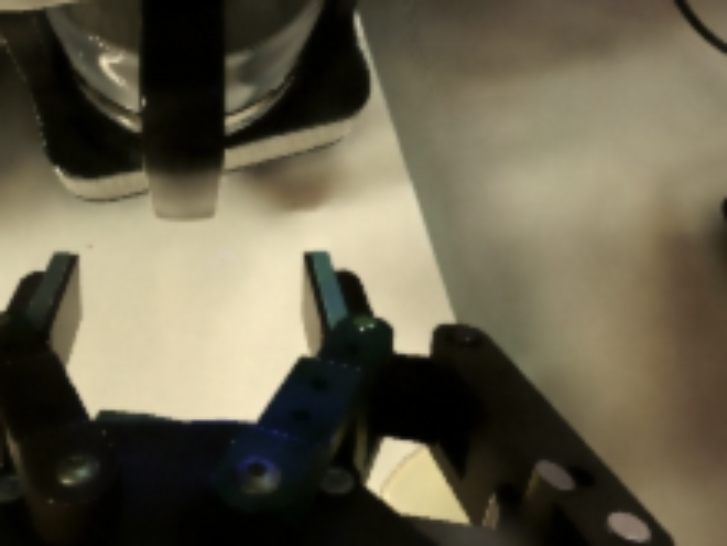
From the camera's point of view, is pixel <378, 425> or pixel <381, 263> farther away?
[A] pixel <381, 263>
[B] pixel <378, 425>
[A]
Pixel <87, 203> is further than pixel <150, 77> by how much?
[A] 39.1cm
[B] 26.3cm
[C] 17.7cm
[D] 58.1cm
[C]
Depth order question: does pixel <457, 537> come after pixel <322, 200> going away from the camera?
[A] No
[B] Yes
[A]
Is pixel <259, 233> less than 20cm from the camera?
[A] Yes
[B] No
[B]
